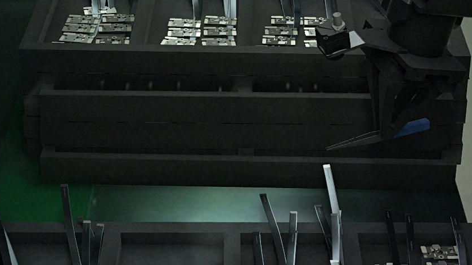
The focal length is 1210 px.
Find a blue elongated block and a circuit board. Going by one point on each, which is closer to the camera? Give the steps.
Blue elongated block: at (409, 128), depth ≈ 120.8 cm
Circuit board: at (118, 26), depth ≈ 137.9 cm
Compare the depths: 120.8 < 137.9
Closer: blue elongated block
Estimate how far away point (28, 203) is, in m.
1.278
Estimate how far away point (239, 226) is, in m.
1.192
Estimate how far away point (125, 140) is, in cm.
131.5
